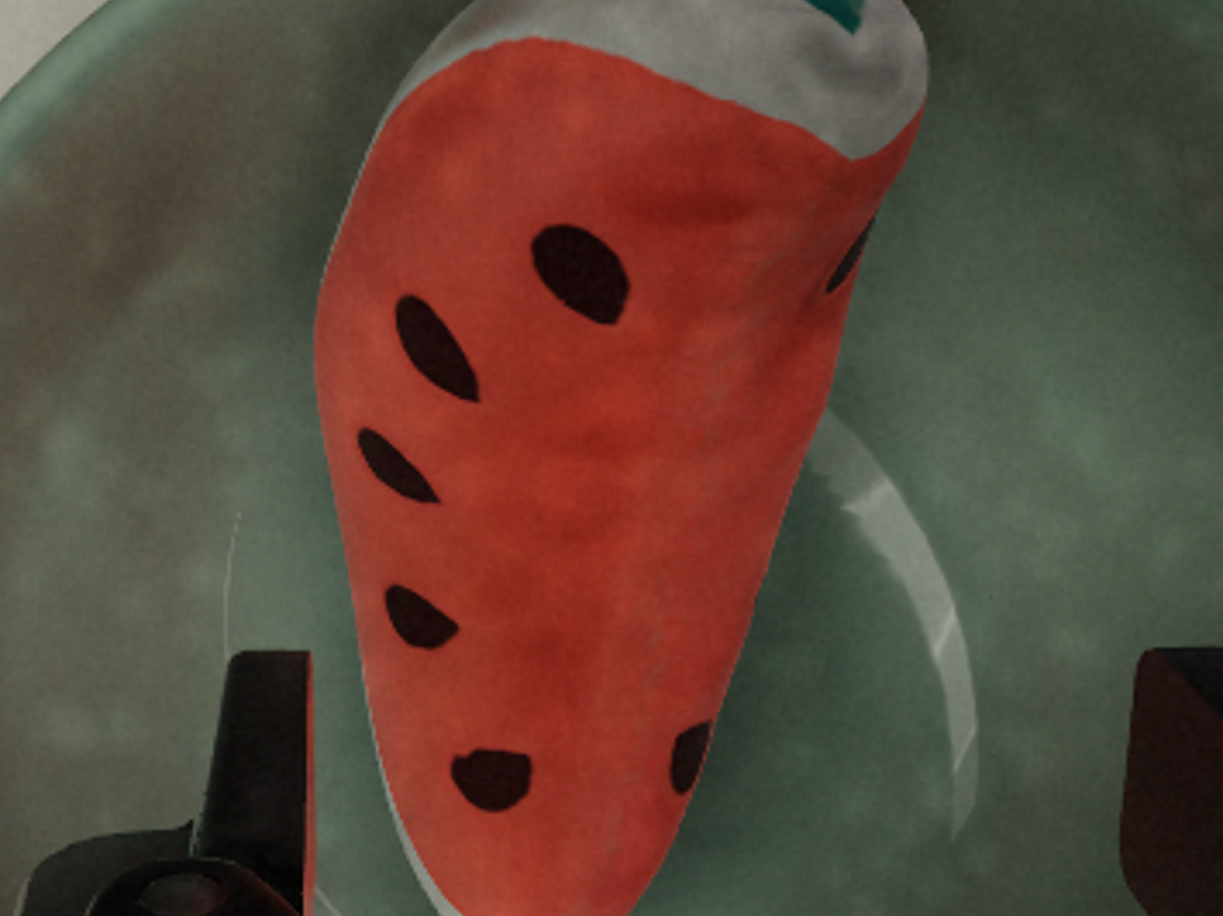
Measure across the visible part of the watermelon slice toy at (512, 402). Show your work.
Physical size ≈ 5.1 cm
Edges: (313, 337), (790, 495)
Apparent size = sqrt((790 - 313)^2 + (495 - 337)^2) = 502 px
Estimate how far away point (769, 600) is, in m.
0.245
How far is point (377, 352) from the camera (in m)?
0.188
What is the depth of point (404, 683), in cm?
21.7
